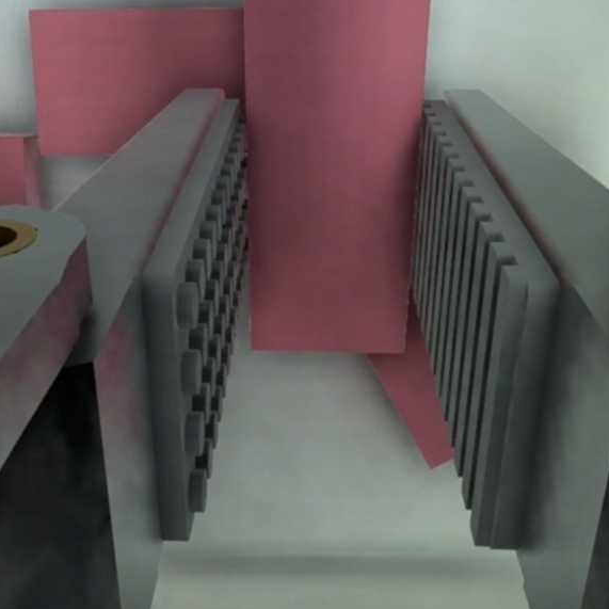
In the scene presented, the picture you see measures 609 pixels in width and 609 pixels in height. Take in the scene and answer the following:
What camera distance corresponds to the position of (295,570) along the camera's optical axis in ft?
0.48

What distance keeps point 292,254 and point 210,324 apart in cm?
4.0

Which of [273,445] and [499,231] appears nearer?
[499,231]

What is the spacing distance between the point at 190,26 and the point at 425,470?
0.264 ft

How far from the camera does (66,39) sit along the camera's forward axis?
116mm

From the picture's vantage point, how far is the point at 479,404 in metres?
0.06

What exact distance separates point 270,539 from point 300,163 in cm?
7.4

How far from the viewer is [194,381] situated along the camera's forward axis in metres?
0.06

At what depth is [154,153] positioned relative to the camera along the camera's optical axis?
7.5cm

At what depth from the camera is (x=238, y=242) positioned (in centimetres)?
9.2

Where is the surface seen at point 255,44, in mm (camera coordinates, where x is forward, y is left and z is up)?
(93, 5, 29)

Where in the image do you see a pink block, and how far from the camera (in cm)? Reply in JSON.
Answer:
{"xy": [357, 131], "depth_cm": 9.7}

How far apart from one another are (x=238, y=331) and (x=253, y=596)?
0.04 metres

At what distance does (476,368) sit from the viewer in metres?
0.06

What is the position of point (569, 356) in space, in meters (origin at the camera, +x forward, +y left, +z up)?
(0.051, -0.016, -0.003)

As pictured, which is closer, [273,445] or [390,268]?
[390,268]

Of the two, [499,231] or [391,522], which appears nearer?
[499,231]

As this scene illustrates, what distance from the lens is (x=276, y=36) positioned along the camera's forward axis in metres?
0.09
